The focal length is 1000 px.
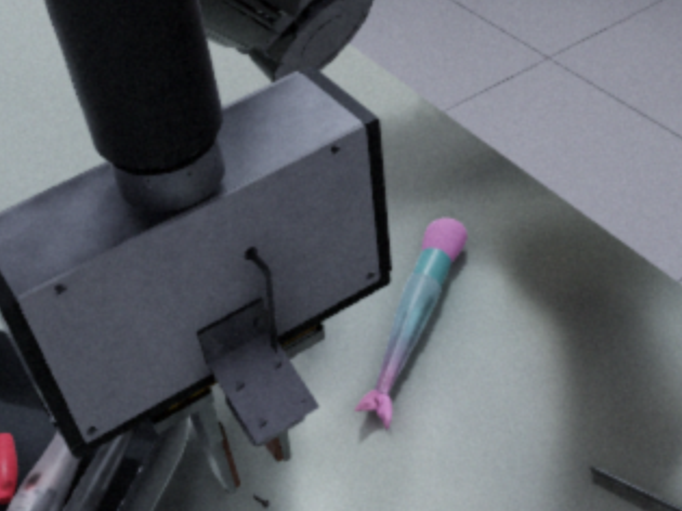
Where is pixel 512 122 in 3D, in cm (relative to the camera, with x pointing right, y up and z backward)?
(31.8, 24.9, -189.4)

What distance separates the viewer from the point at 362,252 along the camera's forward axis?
0.380m

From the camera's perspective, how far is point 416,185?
63.6cm

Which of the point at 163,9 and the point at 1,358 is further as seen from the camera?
the point at 1,358

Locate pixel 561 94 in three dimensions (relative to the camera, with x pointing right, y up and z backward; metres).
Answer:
(0.419, 0.308, -1.940)

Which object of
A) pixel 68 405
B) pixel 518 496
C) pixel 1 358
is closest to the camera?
pixel 68 405

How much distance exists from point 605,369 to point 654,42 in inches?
65.21

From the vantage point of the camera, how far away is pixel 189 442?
0.510 meters

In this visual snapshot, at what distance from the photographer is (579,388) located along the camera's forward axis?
0.513 metres

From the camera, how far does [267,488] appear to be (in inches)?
19.17

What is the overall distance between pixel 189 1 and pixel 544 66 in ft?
5.942

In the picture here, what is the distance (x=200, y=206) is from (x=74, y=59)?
64mm

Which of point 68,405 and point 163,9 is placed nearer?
point 163,9

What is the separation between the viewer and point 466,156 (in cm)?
65.1

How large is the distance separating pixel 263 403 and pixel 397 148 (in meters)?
0.336

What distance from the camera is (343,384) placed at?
1.734 feet

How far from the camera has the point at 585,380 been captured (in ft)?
1.696
